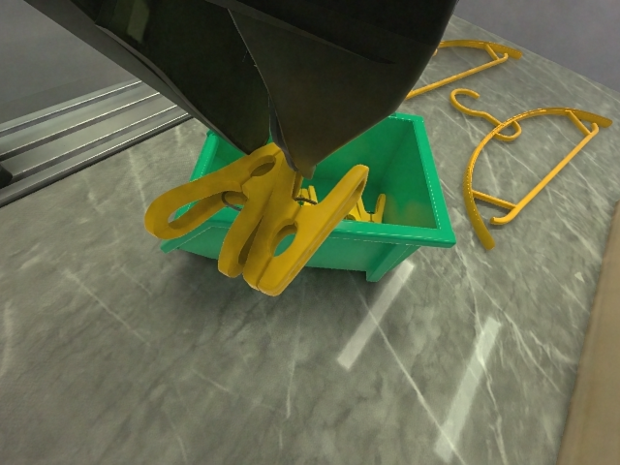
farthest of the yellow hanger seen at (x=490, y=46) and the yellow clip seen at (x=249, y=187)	The yellow hanger.
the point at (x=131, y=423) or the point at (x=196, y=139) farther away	The point at (x=196, y=139).
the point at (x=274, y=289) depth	0.074 m.
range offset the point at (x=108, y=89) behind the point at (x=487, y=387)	0.127 m.
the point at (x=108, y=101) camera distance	0.299 m.
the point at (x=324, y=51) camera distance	0.025 m.
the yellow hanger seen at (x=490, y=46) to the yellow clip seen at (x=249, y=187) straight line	0.636 m.
